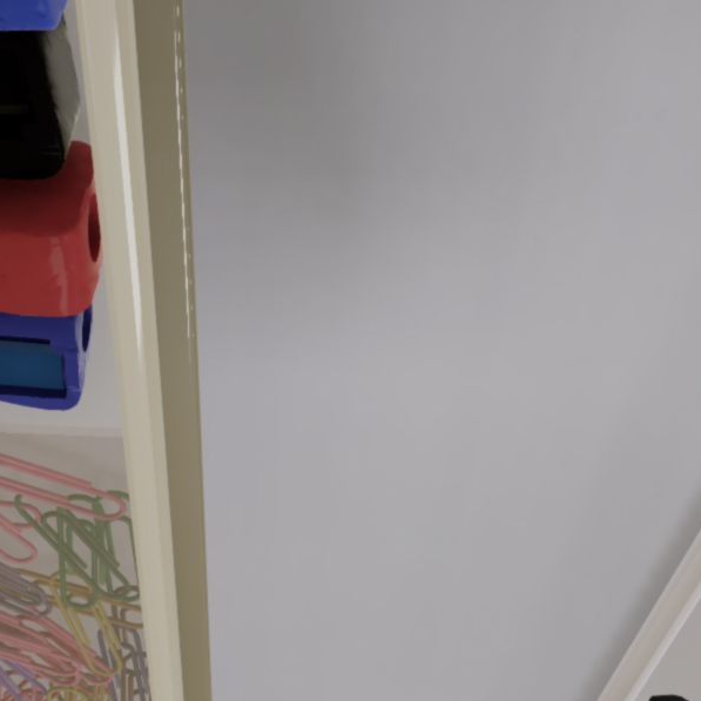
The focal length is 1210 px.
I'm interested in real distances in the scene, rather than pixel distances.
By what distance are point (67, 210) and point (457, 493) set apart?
8.7 cm

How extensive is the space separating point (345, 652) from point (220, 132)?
117 millimetres

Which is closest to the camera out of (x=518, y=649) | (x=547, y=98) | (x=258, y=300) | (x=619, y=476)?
(x=547, y=98)

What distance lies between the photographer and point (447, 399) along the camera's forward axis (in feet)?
0.600

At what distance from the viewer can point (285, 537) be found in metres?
0.205

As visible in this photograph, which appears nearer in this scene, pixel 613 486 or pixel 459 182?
pixel 459 182

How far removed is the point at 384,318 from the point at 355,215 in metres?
0.018

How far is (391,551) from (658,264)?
0.072m

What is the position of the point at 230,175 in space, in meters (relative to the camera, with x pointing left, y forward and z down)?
(0.015, 0.155, -0.022)

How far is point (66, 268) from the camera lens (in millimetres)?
138

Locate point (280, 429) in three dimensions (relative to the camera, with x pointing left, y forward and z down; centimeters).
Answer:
(1.1, 18.7, 1.2)

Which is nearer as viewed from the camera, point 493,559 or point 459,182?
point 459,182

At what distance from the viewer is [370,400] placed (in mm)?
183

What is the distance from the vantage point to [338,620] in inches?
8.76

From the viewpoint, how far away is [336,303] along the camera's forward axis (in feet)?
0.557

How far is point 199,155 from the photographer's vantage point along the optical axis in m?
0.153

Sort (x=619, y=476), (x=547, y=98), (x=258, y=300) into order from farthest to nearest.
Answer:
1. (x=619, y=476)
2. (x=258, y=300)
3. (x=547, y=98)

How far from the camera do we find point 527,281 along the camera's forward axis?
0.167 metres

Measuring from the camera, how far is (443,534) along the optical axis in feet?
0.673

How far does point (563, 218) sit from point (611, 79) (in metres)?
0.021

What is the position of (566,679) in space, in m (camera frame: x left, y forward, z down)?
(-0.043, 0.237, 0.065)

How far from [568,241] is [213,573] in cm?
9.1

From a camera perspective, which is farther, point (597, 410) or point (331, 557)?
point (331, 557)
